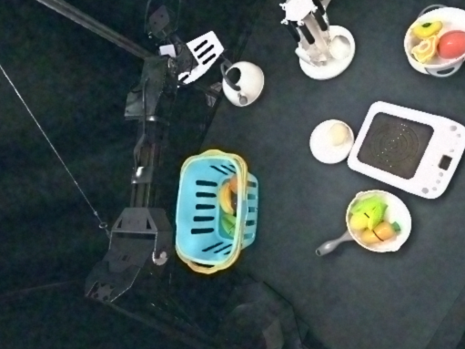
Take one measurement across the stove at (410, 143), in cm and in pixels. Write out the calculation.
Physical span ≈ 15.5 cm
Opposite edges: (393, 185), (423, 112)
Span in the image = sqrt((423 - 393)^2 + (185 - 112)^2) = 79 px
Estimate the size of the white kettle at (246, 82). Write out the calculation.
Physical span ≈ 12.0 cm
Opposite edges: (222, 82), (265, 82)
Span in the image = 265 - 222 = 43 px
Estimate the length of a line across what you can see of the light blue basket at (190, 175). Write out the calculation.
Physical span ≈ 27.4 cm
Opposite edges: (213, 272), (220, 150)
Span in the image = sqrt((220 - 213)^2 + (272 - 150)^2) = 122 px
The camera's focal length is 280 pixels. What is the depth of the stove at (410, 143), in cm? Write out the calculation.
Distance from the camera = focal length * physical span / span in the image = 280 * 15.5 / 79 = 54.9 cm
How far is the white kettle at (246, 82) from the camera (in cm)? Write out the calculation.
Distance from the camera = focal length * physical span / span in the image = 280 * 12.0 / 43 = 78.1 cm
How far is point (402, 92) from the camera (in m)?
0.598
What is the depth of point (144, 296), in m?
0.346
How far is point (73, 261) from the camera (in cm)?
70.1
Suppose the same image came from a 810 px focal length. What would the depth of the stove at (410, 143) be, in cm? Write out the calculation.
Distance from the camera = focal length * physical span / span in the image = 810 * 15.5 / 79 = 158.9 cm
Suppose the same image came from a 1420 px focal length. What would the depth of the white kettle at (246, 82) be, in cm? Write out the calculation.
Distance from the camera = focal length * physical span / span in the image = 1420 * 12.0 / 43 = 396.3 cm
